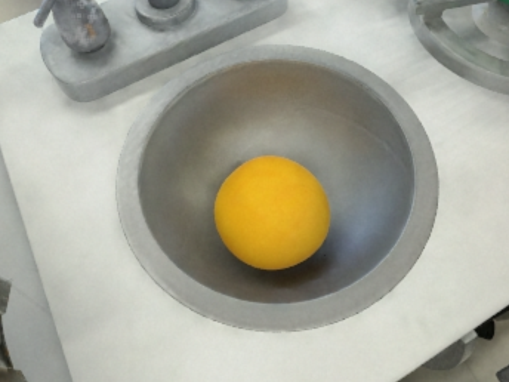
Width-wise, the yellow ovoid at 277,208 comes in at 2.4 in.
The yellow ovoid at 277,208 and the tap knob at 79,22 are 5.6 in apart.
